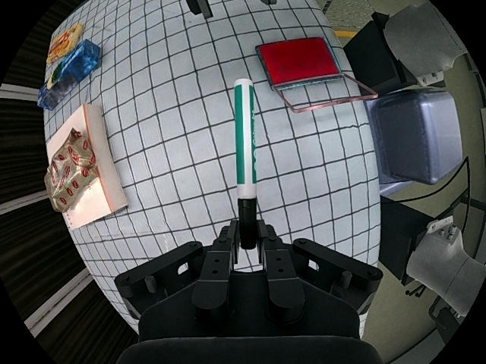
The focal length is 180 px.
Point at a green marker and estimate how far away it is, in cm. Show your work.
Position in the image: (247, 170)
Opposite edges: (235, 139), (255, 138)
Size in pixels = sqrt((255 - 235)**2 + (139 - 138)**2) = 20 px
True size ~ 1.6 cm
Depth = focal length * true size / size in pixels = 180 * 1.6 / 20 = 14.4 cm
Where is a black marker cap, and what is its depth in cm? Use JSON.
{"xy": [250, 205], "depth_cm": 14.0}
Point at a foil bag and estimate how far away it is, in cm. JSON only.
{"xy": [67, 181], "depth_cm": 19.2}
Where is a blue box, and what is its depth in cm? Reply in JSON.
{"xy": [75, 70], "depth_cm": 19.6}
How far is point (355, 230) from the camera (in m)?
0.272
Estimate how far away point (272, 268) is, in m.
0.071
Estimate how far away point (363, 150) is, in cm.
24.8
